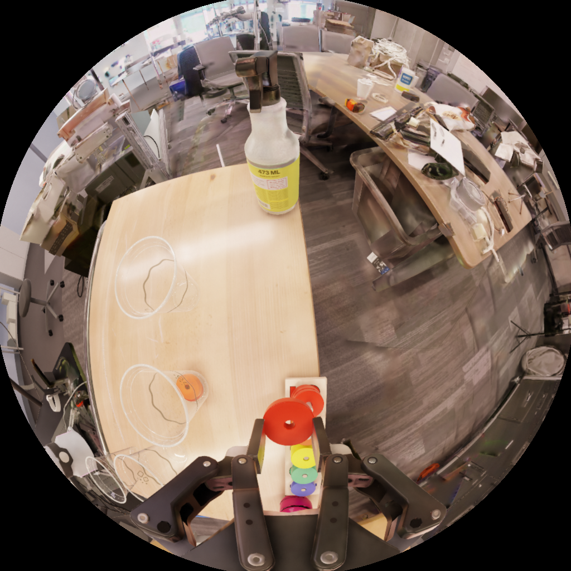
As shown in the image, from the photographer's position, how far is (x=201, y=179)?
338 millimetres

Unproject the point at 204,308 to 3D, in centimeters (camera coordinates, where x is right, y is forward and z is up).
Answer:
(-11.8, 27.7, -3.3)

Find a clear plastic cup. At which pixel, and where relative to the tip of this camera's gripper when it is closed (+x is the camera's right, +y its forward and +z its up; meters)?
(179, 402), offset (-0.155, 0.105, -0.067)

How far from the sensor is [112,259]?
303 mm

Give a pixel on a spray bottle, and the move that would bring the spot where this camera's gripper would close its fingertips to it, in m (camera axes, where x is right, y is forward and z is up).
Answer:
(261, 146), offset (-0.029, 0.061, 0.252)

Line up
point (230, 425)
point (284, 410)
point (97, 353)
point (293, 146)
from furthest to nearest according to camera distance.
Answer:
point (97, 353), point (230, 425), point (293, 146), point (284, 410)

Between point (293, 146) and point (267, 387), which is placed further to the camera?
point (267, 387)

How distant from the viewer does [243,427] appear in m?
0.235

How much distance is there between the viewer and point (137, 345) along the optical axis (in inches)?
10.36

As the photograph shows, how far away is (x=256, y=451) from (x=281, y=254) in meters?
0.252

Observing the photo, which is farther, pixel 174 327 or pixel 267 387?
pixel 174 327

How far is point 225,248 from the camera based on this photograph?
299mm

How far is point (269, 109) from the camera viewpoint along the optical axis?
137mm

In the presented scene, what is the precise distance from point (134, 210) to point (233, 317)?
334 mm

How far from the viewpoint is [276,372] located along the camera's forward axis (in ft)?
0.836

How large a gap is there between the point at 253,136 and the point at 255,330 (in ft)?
0.800

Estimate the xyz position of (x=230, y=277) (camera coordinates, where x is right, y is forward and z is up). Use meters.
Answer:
(-0.082, 0.288, 0.011)

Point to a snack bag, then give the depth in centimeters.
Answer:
(429, 110), 69.5 centimeters

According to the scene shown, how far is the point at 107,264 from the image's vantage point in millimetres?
300

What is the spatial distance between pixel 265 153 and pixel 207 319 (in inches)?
9.07

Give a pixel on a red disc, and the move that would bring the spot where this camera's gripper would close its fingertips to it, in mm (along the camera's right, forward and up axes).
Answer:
[297,407], offset (6, -2, 19)
